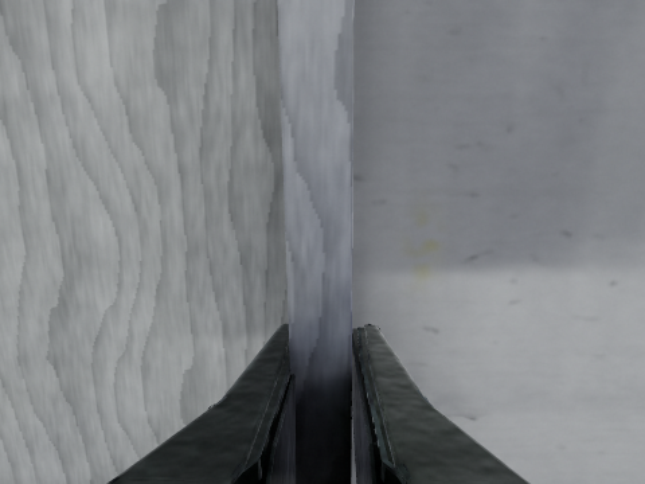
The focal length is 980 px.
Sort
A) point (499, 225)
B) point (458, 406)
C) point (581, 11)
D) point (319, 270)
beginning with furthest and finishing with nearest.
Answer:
point (458, 406)
point (499, 225)
point (581, 11)
point (319, 270)

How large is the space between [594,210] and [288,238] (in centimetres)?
7.3

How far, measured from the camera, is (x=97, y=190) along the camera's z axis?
0.503 ft

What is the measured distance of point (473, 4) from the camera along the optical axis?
14.9cm

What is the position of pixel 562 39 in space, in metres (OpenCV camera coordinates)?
(0.037, -0.032, 0.151)

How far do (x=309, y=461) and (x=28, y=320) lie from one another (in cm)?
6.0

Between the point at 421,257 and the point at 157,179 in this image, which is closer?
the point at 157,179

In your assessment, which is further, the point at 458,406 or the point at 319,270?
the point at 458,406

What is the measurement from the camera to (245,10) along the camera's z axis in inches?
5.44

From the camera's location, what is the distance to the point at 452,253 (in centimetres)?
17.3

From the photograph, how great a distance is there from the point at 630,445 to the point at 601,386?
18 mm

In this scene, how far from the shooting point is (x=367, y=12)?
0.15 metres

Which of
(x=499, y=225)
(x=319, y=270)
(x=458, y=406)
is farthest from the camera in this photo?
(x=458, y=406)

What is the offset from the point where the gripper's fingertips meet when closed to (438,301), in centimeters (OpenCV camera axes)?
(2.1, 0.1, 3.5)

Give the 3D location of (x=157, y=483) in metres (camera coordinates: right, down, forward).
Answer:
(-0.015, 0.022, 0.088)

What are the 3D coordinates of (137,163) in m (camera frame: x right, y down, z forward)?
(-0.028, -0.012, 0.151)

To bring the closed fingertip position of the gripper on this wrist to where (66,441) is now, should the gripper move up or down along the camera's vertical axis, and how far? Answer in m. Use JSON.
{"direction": "down", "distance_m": 0.026}

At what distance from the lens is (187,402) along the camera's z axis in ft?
0.57

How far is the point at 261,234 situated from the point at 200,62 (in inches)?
1.17

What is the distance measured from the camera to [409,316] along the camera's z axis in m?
0.18

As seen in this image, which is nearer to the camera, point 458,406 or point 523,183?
point 523,183

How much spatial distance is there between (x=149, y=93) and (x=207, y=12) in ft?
0.05

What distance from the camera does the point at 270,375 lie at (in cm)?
12.1

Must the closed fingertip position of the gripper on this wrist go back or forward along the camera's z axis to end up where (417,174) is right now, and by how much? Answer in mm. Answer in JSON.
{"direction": "forward", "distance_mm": 20}

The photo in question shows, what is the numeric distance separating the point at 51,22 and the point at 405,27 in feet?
0.17

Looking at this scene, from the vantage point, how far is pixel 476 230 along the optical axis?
17.1cm

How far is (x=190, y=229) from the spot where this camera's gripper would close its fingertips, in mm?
27
